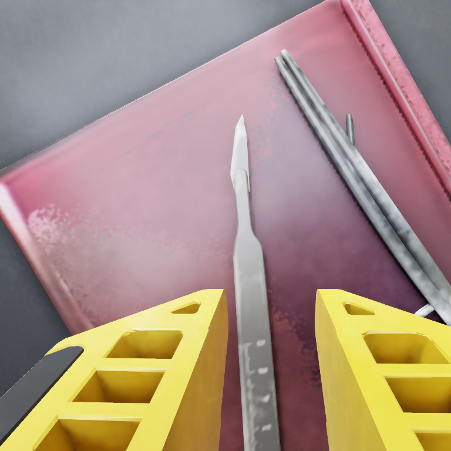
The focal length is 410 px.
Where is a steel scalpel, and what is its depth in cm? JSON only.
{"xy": [253, 351], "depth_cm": 14.1}
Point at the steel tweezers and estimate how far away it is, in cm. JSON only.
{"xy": [375, 205], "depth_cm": 14.0}
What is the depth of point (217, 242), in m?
0.142
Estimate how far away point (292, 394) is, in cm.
14.4
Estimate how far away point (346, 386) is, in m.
0.065
